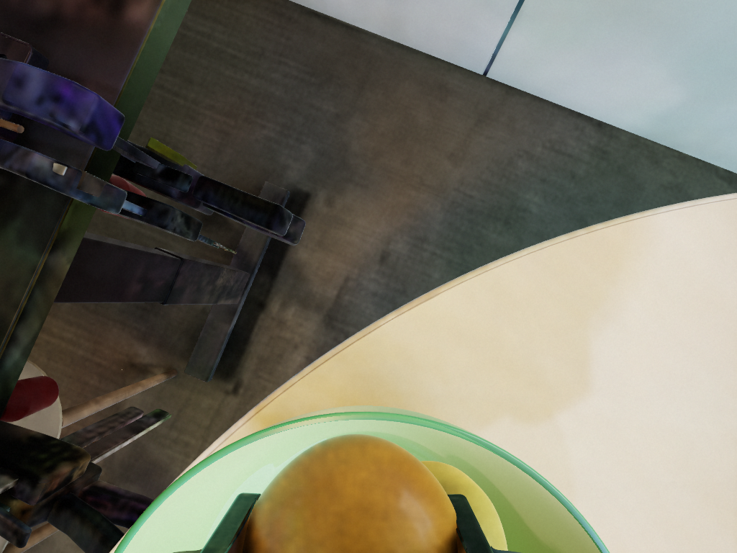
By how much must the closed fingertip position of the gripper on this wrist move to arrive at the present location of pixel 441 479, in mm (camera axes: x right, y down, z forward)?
(31, -1, 27)

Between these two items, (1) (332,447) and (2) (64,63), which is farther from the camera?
(2) (64,63)

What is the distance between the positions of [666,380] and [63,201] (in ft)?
1.037

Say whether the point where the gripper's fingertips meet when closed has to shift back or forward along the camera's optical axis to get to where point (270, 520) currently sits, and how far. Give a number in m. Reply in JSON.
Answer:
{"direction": "back", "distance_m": 0.027}

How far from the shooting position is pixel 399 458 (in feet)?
0.388

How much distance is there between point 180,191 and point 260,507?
0.233 metres

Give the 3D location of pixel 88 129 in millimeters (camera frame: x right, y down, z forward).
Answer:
(-130, -68, 208)

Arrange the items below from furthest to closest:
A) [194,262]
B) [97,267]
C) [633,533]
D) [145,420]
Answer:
1. [194,262]
2. [97,267]
3. [145,420]
4. [633,533]

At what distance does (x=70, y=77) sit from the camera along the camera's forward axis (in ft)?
0.817

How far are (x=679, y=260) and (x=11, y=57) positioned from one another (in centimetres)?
34.9

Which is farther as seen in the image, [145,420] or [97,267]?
[97,267]

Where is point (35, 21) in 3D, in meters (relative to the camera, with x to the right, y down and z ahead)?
(-0.186, -0.142, 0.251)

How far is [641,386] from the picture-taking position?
0.203 meters

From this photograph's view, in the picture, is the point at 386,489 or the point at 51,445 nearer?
the point at 386,489

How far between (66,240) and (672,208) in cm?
31.4

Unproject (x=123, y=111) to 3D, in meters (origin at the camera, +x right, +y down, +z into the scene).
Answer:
(-0.140, -0.094, 0.256)

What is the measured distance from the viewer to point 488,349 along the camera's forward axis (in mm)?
204

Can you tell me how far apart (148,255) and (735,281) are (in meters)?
0.653

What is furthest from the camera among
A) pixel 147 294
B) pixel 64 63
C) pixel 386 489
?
pixel 147 294

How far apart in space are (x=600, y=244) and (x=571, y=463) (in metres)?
0.100

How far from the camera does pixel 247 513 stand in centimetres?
12.1

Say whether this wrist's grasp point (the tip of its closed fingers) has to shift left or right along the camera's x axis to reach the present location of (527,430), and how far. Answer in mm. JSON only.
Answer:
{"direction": "right", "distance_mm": 76}

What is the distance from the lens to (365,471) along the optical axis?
0.368ft

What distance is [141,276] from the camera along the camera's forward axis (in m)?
0.646

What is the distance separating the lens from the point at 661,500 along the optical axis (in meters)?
0.200

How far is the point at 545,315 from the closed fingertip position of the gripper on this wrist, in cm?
12.3

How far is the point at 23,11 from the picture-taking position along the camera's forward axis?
9.89 inches
